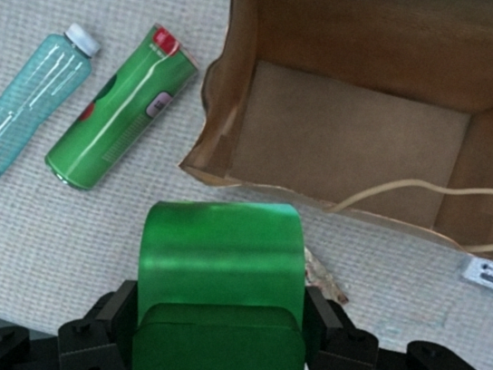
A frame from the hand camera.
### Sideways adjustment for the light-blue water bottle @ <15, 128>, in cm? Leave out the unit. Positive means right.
-25.2

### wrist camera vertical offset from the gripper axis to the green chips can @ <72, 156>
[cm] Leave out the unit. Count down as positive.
-5.1

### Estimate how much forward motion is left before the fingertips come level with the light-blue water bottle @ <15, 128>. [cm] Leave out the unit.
31.6

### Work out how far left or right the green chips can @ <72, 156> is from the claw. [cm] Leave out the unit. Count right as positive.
-17.7

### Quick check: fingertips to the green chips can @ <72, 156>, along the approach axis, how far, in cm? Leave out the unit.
29.4

